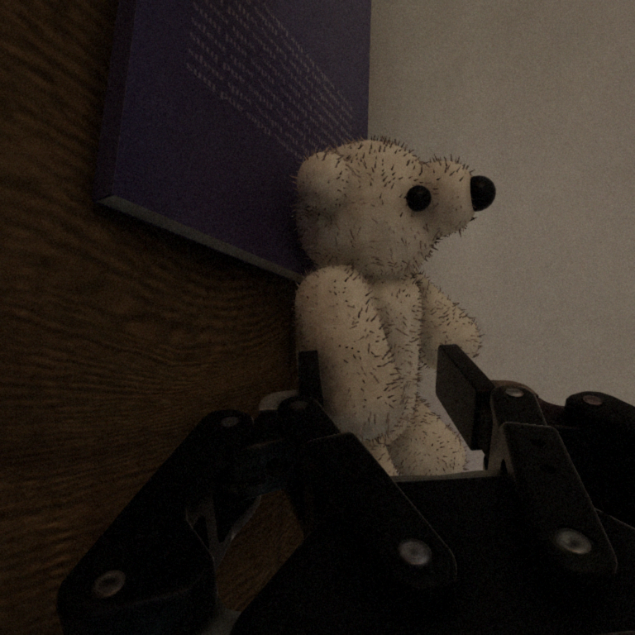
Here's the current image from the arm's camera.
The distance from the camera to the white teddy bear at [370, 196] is 16.7 centimeters.
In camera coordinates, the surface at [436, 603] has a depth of 6.4 centimeters.
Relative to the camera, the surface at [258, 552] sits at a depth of 17.7 centimeters.
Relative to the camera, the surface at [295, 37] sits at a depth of 20.9 centimeters.
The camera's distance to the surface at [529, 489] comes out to 8.1 centimeters.
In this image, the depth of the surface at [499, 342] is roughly 36.0 centimeters.
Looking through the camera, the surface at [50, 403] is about 12.5 centimeters away.
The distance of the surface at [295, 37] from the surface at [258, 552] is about 22.8 centimeters.
